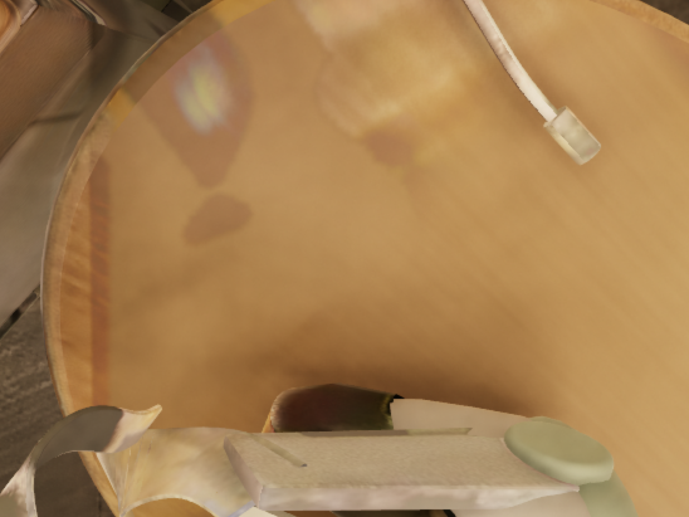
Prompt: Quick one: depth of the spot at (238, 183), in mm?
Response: 262 mm

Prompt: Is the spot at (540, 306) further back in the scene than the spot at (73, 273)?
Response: yes

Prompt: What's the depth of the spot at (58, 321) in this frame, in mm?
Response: 263 mm

